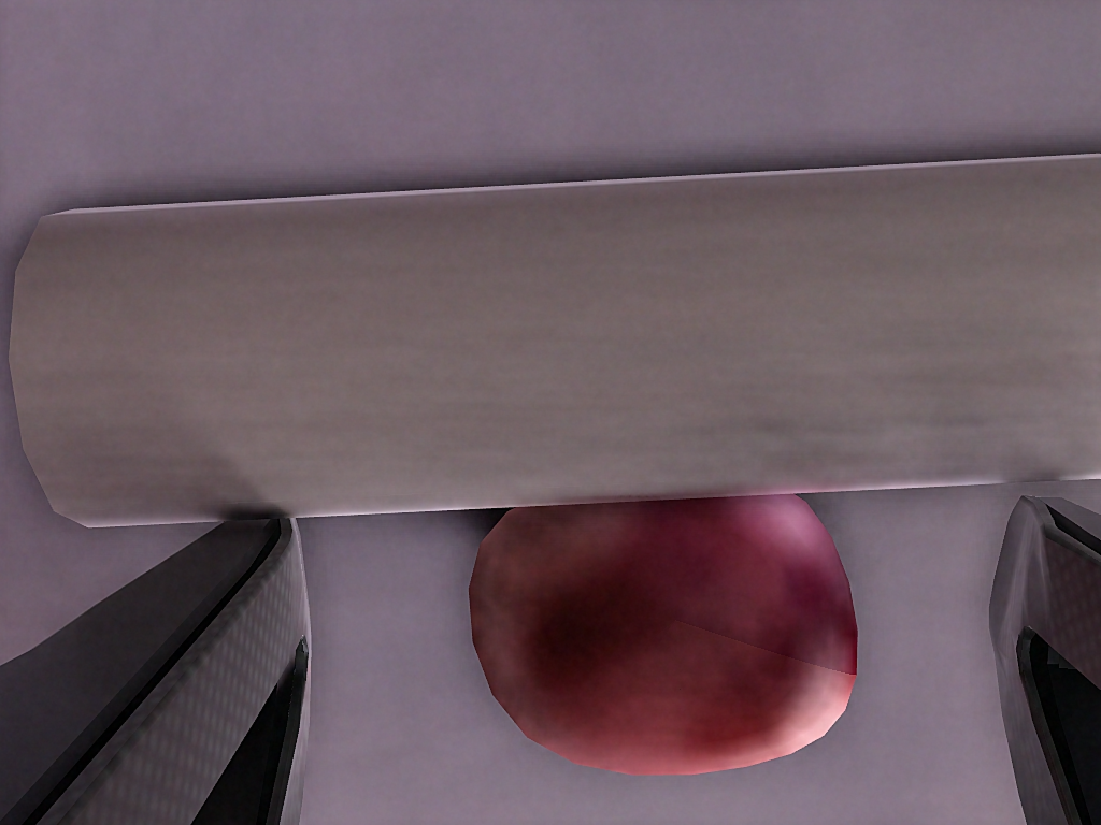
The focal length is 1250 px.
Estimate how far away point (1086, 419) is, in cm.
9.0
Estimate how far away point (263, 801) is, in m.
0.096
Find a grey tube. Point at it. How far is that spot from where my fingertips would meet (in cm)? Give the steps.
Where the fingertips would meet: at (660, 583), depth ≈ 10.9 cm
Grey tube: at (901, 295), depth ≈ 8.8 cm
Forward = object depth - fingertip depth = 8.8 - 10.9 = -2.1 cm
Right of the fingertips ≈ 1.5 cm
Down from the fingertips ≈ -2.3 cm
Distance = √(forward² + right² + down²) = √((-2.1)² + 1.5² + (-2.3)²) = 3.5 cm
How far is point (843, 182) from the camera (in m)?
0.093
